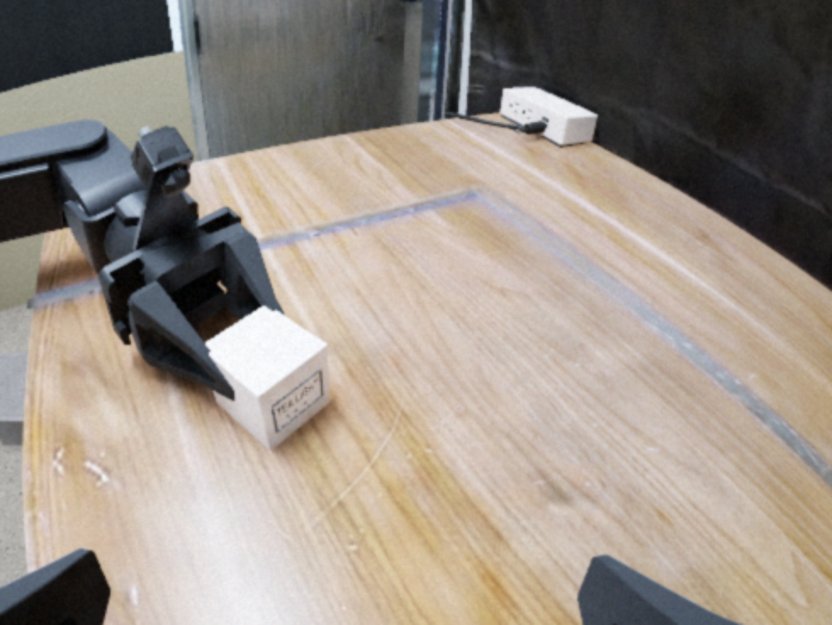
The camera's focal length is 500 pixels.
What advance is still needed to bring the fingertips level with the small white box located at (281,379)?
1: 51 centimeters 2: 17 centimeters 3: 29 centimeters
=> 2
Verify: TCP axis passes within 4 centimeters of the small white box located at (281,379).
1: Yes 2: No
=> 2
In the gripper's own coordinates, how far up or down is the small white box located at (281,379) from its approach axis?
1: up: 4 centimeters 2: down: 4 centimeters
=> 2
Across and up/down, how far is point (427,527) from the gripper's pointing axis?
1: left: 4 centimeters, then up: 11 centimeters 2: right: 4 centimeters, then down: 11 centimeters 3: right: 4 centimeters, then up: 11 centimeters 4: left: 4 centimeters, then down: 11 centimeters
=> 2
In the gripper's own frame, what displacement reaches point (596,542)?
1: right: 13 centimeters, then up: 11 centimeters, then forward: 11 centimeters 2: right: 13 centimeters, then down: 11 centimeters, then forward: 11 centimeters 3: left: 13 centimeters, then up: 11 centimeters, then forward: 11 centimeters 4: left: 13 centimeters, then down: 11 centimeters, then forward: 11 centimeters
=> 2
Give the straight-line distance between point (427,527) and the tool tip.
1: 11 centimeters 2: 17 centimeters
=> 2
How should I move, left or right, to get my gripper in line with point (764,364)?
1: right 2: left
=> 1
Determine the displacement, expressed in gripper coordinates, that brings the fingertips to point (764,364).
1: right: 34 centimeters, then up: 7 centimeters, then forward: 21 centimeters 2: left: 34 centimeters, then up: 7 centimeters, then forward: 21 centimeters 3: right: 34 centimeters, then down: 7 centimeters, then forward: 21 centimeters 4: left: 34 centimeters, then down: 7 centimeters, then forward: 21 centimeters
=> 3
